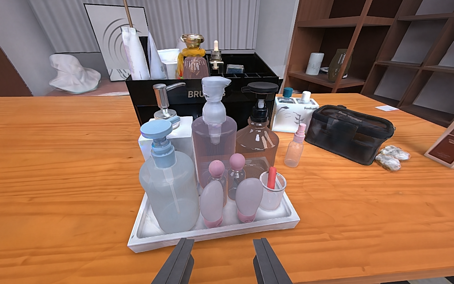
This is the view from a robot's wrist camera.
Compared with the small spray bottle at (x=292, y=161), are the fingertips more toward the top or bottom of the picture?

bottom

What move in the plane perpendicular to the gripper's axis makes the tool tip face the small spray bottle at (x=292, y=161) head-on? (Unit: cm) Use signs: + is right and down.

(+15.8, -6.4)

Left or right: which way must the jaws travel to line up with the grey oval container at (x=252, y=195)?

right

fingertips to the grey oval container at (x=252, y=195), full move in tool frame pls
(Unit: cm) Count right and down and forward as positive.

(+3.9, -2.7, +7.6)

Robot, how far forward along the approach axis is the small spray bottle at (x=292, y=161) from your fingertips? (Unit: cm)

22.3

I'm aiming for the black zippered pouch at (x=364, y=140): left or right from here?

right

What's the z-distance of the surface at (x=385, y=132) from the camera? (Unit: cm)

34.9

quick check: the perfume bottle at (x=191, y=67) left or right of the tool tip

left

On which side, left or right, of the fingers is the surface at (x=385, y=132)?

right

